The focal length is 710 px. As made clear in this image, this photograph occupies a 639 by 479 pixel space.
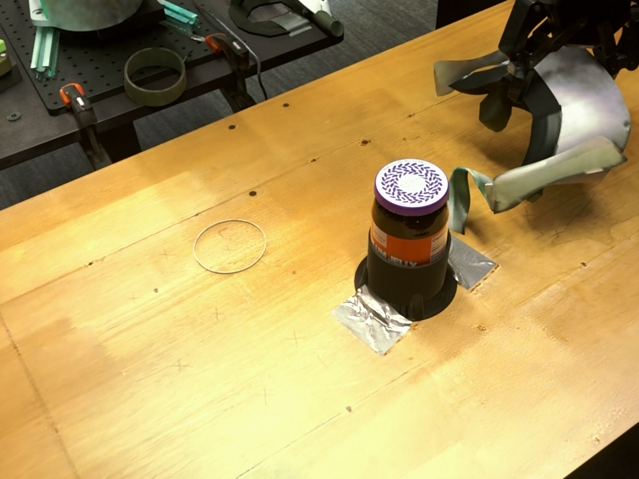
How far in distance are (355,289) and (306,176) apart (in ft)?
0.599

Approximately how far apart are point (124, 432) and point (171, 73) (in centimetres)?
58.0

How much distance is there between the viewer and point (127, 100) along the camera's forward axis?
0.996m

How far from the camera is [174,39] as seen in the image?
1078mm

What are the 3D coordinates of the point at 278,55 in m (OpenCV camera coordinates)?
(-0.061, -0.274, 1.055)

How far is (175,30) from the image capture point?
1090 millimetres

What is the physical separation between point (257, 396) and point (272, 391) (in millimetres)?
14

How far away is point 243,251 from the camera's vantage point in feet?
2.511

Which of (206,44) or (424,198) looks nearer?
(424,198)

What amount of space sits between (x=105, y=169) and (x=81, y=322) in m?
0.235

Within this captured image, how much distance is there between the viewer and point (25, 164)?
7.372ft

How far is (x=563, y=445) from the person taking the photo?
23.38 inches

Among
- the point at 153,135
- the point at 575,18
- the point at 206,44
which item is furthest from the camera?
the point at 153,135

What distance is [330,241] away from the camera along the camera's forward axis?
76.9 centimetres

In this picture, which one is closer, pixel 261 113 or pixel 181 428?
pixel 181 428

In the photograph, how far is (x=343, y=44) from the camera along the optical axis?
2.631 meters

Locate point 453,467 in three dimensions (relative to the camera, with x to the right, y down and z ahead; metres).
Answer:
(0.110, 0.188, 0.586)
